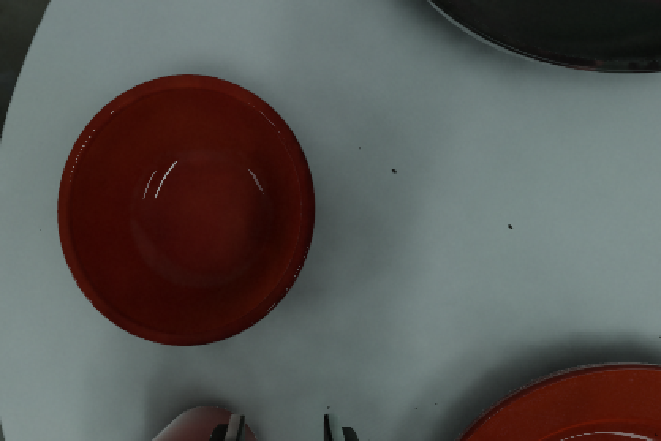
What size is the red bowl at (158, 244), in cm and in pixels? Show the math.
True size ≈ 16.5 cm
Edge pixels: (185, 74), (185, 346)
Size in the image = 346 - 74 = 272 px
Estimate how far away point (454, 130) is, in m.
0.292
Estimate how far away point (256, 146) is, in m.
0.288
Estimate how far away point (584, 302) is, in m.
0.282
